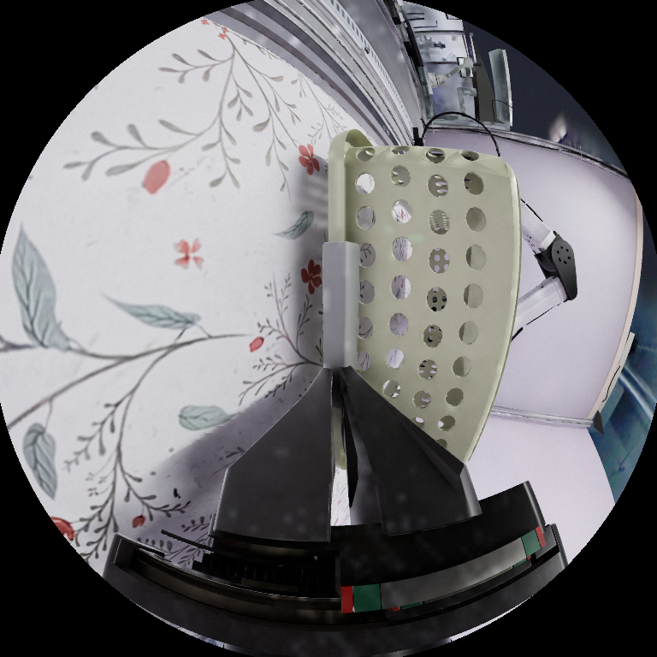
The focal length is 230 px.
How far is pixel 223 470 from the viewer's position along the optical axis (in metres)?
0.08

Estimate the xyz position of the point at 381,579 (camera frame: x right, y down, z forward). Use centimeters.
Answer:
(0.9, 4.1, 2.1)

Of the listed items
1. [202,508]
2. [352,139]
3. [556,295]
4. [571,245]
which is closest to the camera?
[202,508]

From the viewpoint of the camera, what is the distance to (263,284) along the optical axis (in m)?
0.09

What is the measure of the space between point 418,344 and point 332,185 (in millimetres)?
76

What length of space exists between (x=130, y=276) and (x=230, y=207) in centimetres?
4.1

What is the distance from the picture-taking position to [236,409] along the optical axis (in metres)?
0.09

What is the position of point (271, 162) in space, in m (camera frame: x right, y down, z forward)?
(-0.024, -0.069, 0.077)

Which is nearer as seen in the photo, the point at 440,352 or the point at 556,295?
the point at 440,352

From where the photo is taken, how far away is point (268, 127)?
69 mm

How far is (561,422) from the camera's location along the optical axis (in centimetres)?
55.5

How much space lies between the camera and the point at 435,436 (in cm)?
10.1

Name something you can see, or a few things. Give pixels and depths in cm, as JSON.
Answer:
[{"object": "green plastic basket", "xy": [474, 217], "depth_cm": 18.2}]

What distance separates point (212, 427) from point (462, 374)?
0.810 feet

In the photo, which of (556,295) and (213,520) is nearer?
(213,520)

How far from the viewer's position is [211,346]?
7.2 cm

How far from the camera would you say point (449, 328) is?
0.285 ft

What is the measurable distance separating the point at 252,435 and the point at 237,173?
4.28 inches
